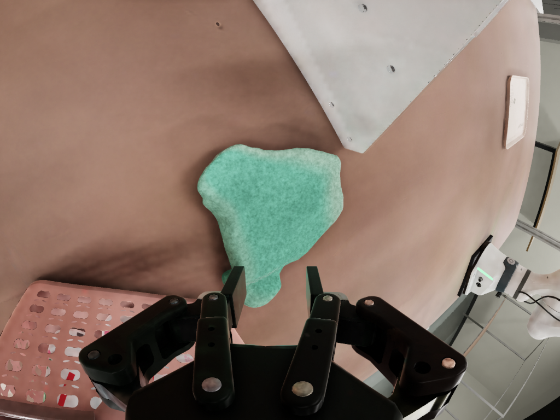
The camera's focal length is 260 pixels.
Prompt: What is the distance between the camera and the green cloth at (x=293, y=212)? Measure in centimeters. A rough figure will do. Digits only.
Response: 26

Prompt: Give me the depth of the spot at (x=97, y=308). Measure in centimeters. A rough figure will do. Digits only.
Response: 18

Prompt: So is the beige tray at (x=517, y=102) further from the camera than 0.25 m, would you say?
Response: Yes.

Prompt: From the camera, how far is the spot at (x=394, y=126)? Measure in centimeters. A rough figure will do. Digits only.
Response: 31

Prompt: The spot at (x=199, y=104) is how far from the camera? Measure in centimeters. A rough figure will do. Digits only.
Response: 20

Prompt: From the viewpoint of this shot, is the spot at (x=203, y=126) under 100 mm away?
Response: No.

